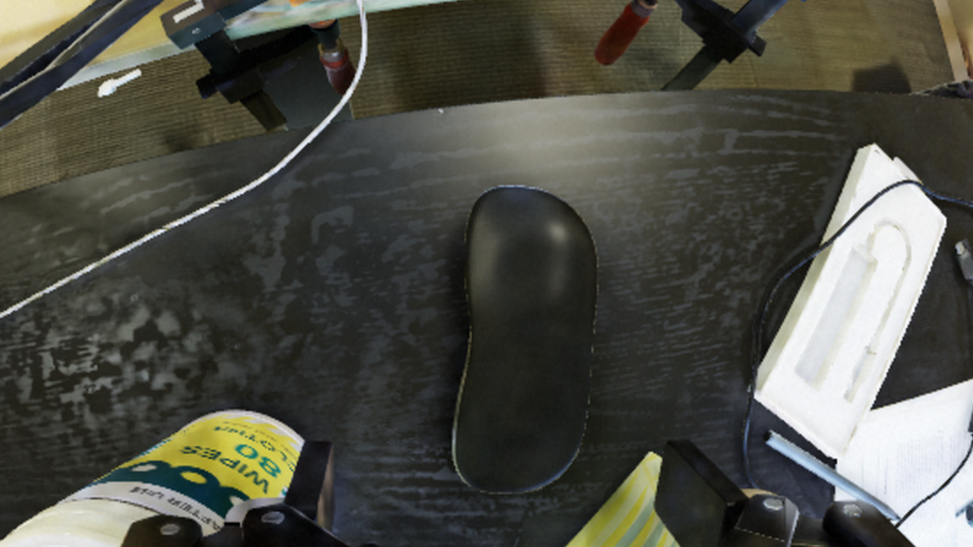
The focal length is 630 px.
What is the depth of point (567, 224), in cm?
31.7
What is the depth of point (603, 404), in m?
0.368
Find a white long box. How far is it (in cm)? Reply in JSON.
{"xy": [852, 339], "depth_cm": 35.1}
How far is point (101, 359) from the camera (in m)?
0.363
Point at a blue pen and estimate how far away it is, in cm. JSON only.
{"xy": [769, 436], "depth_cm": 36.1}
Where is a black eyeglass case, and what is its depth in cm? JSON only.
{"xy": [541, 249], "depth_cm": 31.7}
